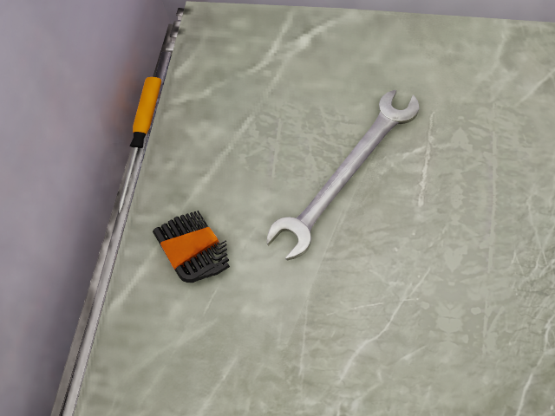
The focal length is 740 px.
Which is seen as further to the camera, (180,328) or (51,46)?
(180,328)

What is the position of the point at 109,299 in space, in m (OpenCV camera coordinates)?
(-0.158, 0.086, 0.693)

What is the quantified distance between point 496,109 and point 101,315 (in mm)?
428

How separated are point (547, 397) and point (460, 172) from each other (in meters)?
0.217

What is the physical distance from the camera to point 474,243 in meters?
0.672

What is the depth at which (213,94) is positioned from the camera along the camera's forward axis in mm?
775

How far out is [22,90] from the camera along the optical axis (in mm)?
600

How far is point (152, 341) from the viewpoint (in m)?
0.671

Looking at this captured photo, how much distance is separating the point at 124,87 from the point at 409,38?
0.304m

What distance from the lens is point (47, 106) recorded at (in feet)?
2.098

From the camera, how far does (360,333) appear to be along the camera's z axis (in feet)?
2.135

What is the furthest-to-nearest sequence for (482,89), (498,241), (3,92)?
(482,89)
(498,241)
(3,92)

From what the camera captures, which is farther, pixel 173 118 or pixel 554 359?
pixel 173 118

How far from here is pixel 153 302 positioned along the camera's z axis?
0.687 m

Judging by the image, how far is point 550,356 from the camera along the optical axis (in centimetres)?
62.3

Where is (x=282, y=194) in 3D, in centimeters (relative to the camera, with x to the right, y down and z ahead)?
(0.5, -1.3, 71.6)

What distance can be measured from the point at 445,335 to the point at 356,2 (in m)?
0.366
